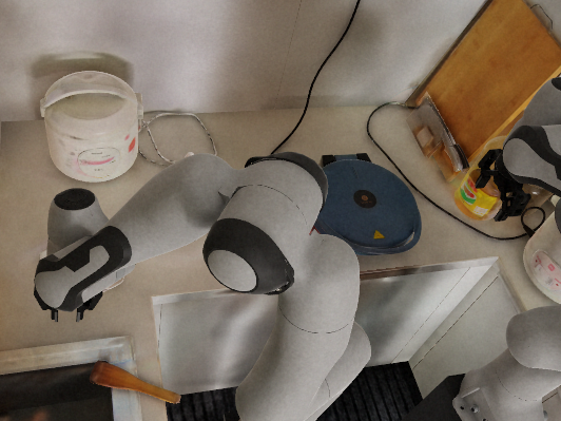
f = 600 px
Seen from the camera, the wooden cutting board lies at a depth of 165 centimetres.
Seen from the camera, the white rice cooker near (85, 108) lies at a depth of 146 centimetres.
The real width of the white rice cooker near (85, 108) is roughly 24 centimetres.
